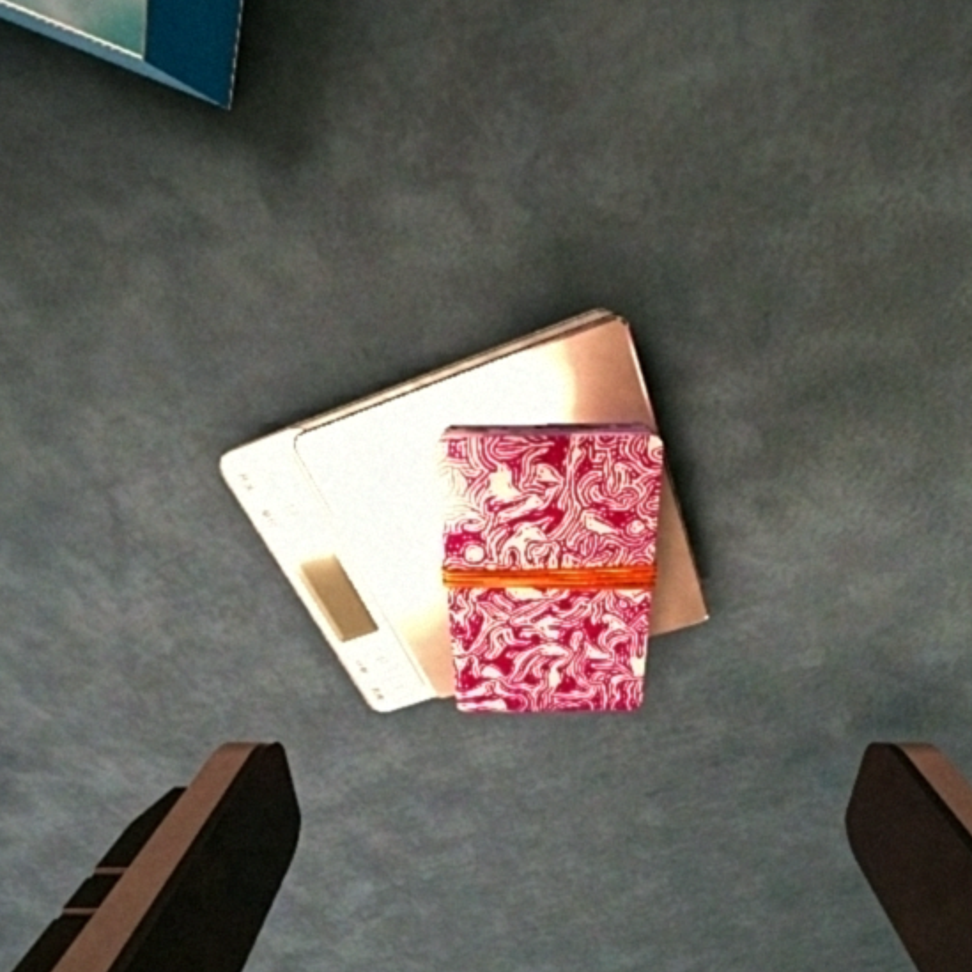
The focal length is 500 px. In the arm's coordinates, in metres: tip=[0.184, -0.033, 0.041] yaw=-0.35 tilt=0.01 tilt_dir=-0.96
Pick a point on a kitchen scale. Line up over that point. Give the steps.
Kitchen scale: at (340, 556)
Going straight down, the gripper lands at: (557, 562)
Error right in the picture ≈ -0.068 m
Error up in the picture ≈ -0.008 m
Picture right, in the arm's axes = (cos(yaw), sin(yaw)) = (cos(-0.35), sin(-0.35)) = (0.939, -0.343)
Picture up, in the arm's axes = (-sin(yaw), cos(yaw)) = (0.343, 0.939)
Move = error right × picture right + error up × picture up = -0.068 × (0.939, -0.343) + (-0.008) × (0.343, 0.939) = (-0.067, 0.016) m
Target = tip + move = (0.184, -0.033) + (-0.067, 0.016) = (0.117, -0.017) m
Distance to move = √((-0.067)² + 0.016²) = 0.069 m
Already lined up (within 0.02 m)? 0.069 ≥ 0.02, so no
